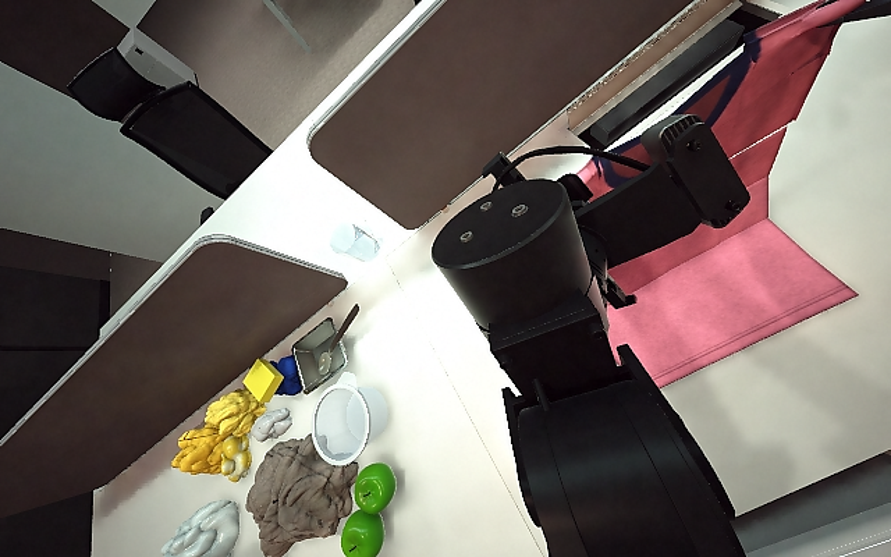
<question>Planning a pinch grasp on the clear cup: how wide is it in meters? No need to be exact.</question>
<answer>0.12</answer>
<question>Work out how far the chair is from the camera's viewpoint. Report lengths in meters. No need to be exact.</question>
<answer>1.18</answer>
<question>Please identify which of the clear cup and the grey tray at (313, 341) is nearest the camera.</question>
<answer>clear cup</answer>
